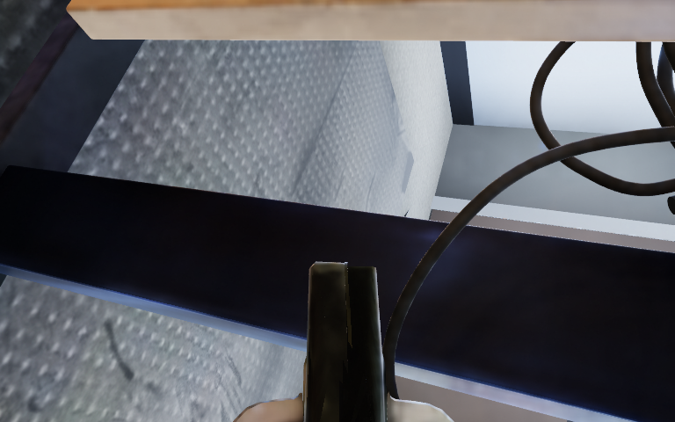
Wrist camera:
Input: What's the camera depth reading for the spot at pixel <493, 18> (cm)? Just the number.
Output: 11.4
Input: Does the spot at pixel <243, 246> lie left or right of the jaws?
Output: left
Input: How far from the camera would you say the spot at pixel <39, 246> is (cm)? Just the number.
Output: 38.0
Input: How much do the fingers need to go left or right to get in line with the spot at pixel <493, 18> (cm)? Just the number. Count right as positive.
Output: +3.3
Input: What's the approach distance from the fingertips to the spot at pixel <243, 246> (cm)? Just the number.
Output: 14.9
